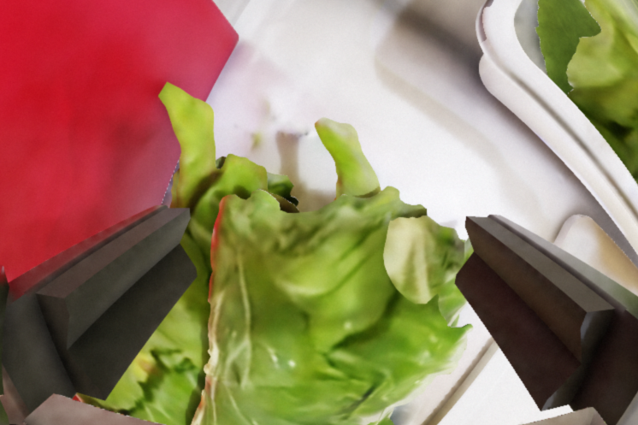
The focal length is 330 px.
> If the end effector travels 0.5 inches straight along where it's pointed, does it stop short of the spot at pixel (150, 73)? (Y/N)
Y
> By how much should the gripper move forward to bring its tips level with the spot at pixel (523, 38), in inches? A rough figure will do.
About 3 inches
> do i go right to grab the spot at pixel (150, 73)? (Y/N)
N
